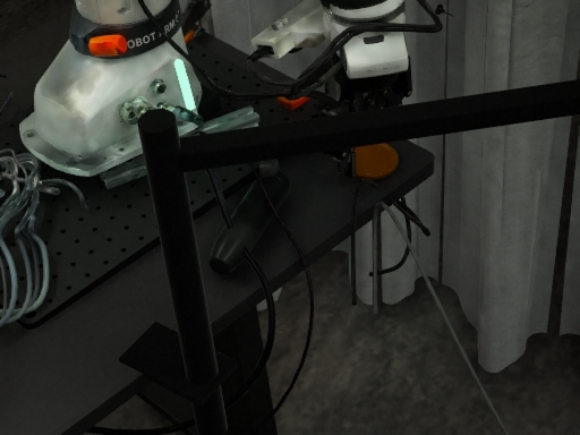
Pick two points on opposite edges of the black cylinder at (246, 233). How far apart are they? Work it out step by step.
Actual size: about 3.2 cm
Edges: (233, 224), (256, 240)
Size in the image = sqrt((256 - 233)^2 + (240 - 224)^2) = 28 px
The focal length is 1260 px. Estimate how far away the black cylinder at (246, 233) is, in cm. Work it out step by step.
Distance = focal length * actual size / size in the image = 1260 * 3.2 / 28 = 144.0 cm
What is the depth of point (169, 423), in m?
2.296
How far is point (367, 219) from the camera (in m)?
1.438
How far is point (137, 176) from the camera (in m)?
1.468
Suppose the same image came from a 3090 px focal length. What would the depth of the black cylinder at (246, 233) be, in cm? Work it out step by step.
Distance = focal length * actual size / size in the image = 3090 * 3.2 / 28 = 353.1 cm
